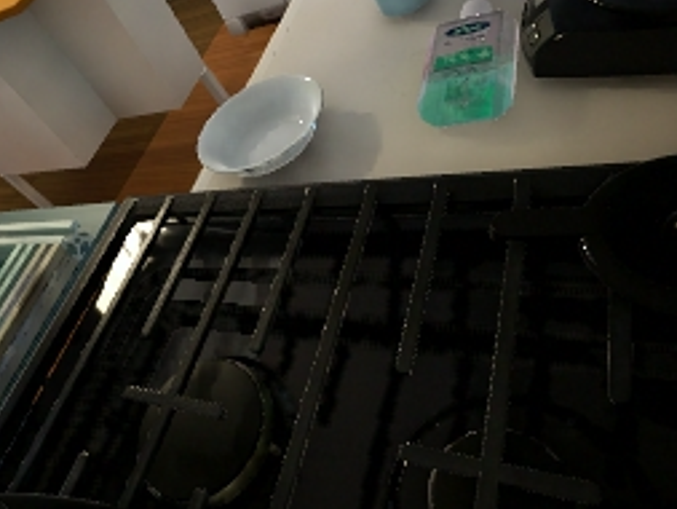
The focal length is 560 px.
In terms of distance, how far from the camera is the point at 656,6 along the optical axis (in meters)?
0.411

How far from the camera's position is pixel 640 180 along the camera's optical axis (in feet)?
1.140

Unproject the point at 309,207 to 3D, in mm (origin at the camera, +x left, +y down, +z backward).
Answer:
(25, -37, -437)

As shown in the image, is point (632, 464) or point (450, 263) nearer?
point (632, 464)

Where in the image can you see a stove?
[429, 196]

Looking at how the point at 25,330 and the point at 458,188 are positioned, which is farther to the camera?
the point at 25,330

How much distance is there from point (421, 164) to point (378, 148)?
0.048 meters

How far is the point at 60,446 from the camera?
43.3cm

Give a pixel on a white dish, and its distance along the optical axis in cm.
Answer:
(263, 121), 58.5 cm

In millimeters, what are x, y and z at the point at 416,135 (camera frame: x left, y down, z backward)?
(-63, -103, -497)

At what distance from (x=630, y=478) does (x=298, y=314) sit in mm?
224

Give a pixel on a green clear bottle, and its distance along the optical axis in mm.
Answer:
(461,70), 464 mm

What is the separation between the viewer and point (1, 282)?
0.638 meters

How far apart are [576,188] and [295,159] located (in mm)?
254

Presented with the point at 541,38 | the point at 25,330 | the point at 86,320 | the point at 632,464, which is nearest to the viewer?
the point at 632,464

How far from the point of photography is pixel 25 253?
0.646 m

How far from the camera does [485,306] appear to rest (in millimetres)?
391

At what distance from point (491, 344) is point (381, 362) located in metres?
0.074

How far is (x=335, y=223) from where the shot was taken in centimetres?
47.3

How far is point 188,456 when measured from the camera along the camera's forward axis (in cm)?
38.2
